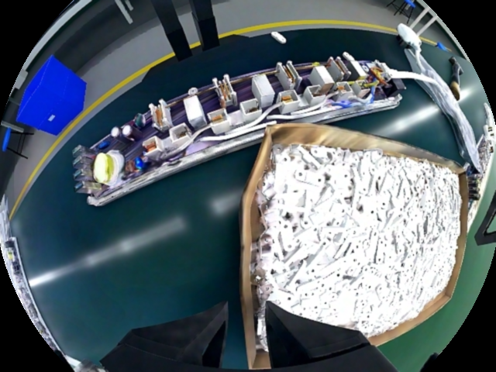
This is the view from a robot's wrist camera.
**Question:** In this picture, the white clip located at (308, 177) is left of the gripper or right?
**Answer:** right

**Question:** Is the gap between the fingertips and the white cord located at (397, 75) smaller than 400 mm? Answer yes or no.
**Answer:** yes

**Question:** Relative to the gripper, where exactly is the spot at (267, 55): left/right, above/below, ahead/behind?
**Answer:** 21 mm right; 217 mm up; 33 mm forward

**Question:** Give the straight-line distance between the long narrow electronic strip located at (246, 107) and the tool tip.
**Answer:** 137 mm

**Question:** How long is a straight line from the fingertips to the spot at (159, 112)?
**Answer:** 152 mm

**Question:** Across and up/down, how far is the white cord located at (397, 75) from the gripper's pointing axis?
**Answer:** 173 mm right; 208 mm up

